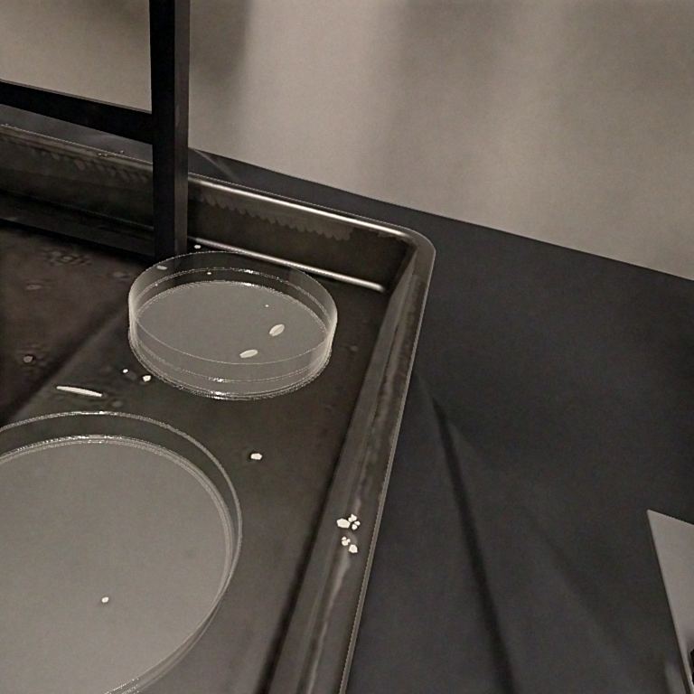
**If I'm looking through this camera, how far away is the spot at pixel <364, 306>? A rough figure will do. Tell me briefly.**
Close to 31 centimetres.

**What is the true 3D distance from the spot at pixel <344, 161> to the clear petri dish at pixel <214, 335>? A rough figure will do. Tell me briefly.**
Close to 24 centimetres.

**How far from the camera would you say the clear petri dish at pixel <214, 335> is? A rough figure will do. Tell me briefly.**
It's 26 centimetres away.

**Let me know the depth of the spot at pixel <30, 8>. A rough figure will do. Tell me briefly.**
Maybe 43 centimetres.

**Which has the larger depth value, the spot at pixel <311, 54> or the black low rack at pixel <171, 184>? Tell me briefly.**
I'd go with the spot at pixel <311, 54>.

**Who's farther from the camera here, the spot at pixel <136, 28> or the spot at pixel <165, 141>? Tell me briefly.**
I'd go with the spot at pixel <136, 28>.

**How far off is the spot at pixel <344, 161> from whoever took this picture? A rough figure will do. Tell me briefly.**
Depth: 44 centimetres.

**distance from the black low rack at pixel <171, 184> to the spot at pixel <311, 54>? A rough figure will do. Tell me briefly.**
That's roughly 19 centimetres.

